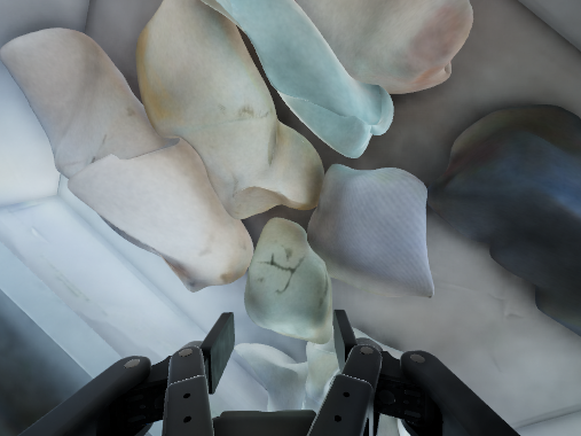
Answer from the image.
The z-distance from the camera to the pale turquoise folded cloth at pixel (336, 93) is 3.7 inches.
The camera sees the spot at (461, 25) at a depth of 2.8 inches.
The distance from the camera to the spot at (508, 294) is 5.7 inches.
